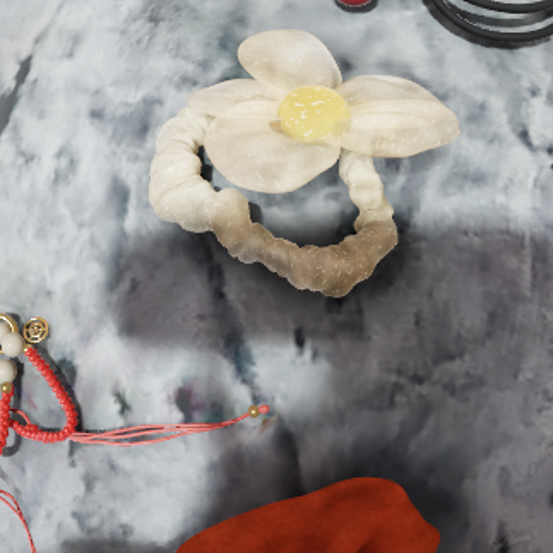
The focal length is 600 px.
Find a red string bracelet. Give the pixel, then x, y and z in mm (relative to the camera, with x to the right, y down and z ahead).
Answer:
[9, 334], at (-78, 14, 163)

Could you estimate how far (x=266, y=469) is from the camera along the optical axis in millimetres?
159

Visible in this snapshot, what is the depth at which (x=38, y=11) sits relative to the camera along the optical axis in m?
0.186

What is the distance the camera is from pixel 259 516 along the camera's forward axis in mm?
128

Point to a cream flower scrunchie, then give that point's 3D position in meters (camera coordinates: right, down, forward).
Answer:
(257, 124), at (-0.005, -0.039, 0.151)

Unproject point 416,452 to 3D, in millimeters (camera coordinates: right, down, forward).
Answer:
(39, 47, 154)

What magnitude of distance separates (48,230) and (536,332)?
0.478ft

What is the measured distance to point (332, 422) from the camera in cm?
15.8

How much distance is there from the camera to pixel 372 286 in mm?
161

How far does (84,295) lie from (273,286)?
56 mm

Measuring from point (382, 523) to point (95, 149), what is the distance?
0.133 m

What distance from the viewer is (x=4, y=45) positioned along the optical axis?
186 millimetres

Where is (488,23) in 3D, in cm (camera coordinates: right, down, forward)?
(6.6, -8.5, 17.5)

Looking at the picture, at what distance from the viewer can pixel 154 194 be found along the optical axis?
0.152m

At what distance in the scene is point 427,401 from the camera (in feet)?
0.511

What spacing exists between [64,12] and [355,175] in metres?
0.118

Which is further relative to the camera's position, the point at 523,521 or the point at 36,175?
the point at 36,175
